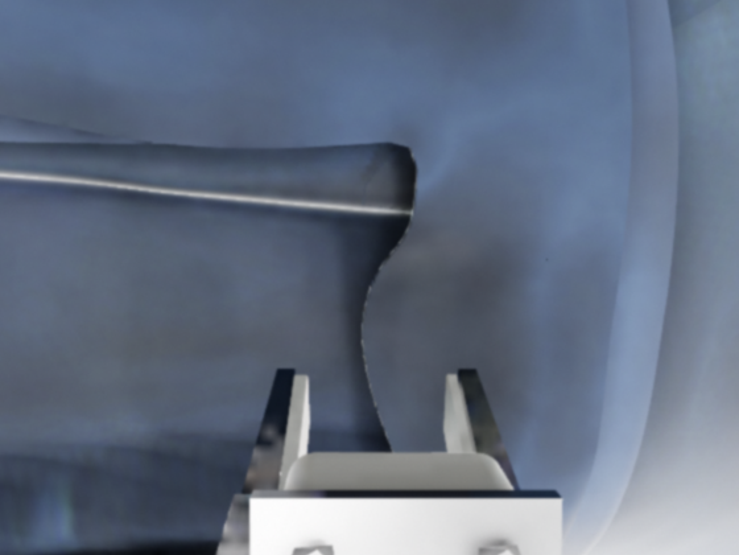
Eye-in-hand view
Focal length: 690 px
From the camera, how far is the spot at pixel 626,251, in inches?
Roughly 6.9 in

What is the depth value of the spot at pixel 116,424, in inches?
Roughly 7.5 in

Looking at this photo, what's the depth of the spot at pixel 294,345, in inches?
Roughly 7.4 in

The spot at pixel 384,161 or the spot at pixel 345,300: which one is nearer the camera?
The spot at pixel 384,161

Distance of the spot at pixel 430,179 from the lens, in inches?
Roughly 5.9 in

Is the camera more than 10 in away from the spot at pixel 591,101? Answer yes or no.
No

